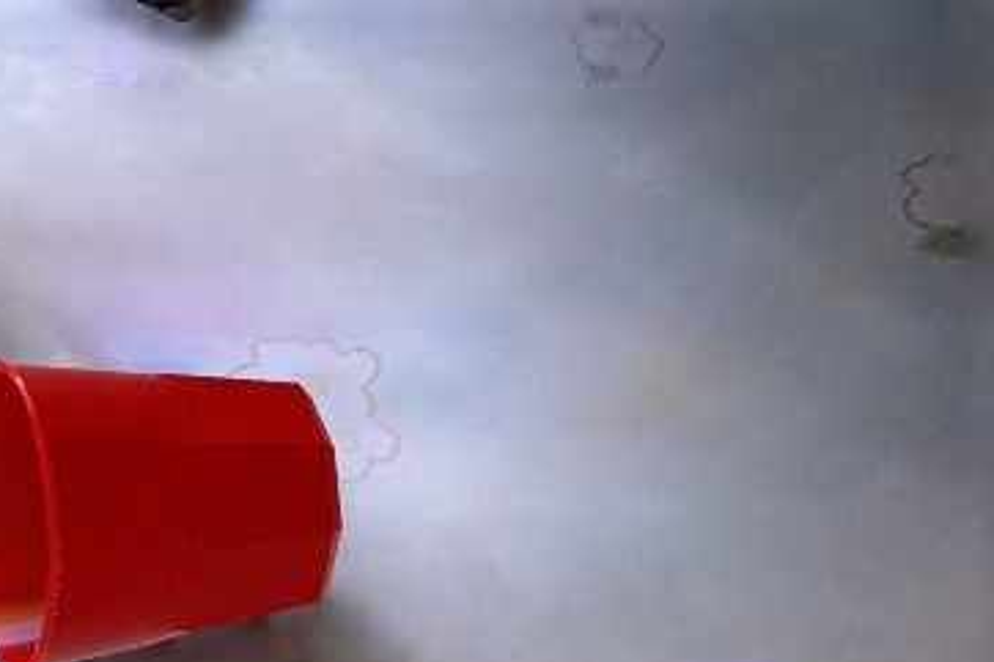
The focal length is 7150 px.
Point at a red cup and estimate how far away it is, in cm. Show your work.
Position in the image: (122, 484)
Edge pixels: (151, 373), (151, 645)
Apparent size = 645 − 373 = 272 px
Real size ≈ 5.5 cm
Depth = focal length × real size / apparent size = 7150 × 5.5 / 272 = 144.6 cm
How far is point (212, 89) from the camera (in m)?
1.61
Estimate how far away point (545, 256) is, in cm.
156.5
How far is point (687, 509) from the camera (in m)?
1.50
